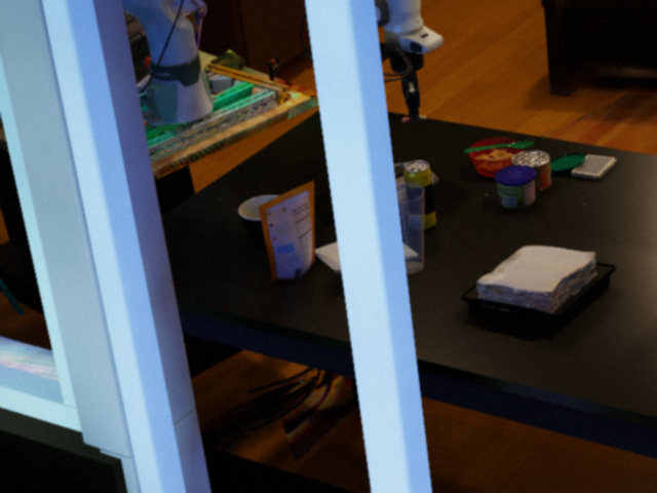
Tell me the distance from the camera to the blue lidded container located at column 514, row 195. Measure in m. 4.1
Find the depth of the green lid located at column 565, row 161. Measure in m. 4.3
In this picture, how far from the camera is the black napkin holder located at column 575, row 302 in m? 3.7
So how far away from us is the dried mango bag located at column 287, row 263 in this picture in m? 3.9
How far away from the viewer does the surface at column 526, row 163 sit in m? 4.2
